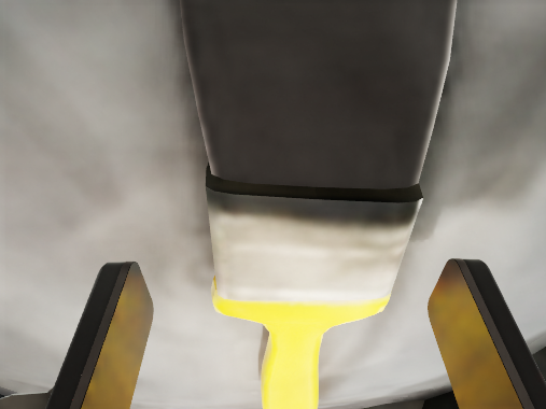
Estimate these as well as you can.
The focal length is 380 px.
closer to viewer pixel (437, 320) vs pixel (434, 376): pixel (437, 320)
closer to viewer pixel (318, 169) vs pixel (63, 330): pixel (318, 169)
closer to viewer pixel (151, 365) vs pixel (345, 100): pixel (345, 100)
camera-to-pixel (399, 372) distance: 0.164 m
pixel (63, 330) to pixel (345, 100) straight line: 0.134 m
pixel (399, 372) ↔ pixel (318, 169) distance: 0.131 m
